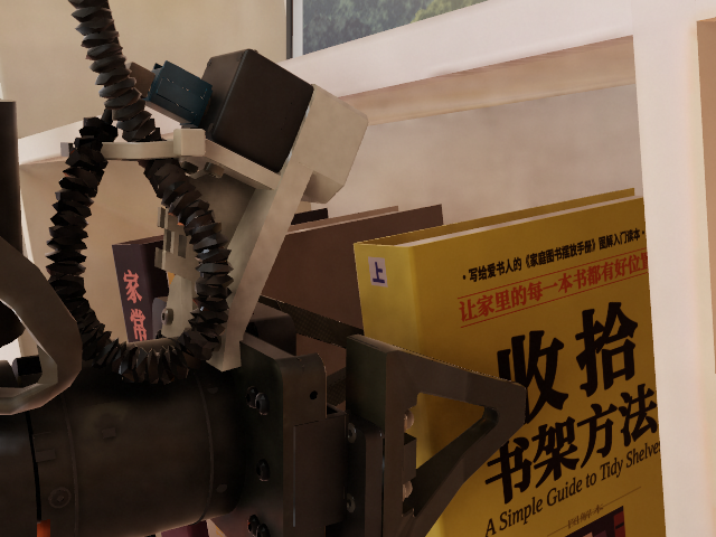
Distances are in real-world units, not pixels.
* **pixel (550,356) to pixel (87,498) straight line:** 18.9 cm
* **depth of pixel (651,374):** 34.7 cm
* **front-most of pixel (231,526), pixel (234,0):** pixel (231,526)
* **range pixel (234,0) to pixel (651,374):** 50.9 cm
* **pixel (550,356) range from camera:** 31.1 cm
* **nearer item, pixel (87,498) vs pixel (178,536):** pixel (87,498)
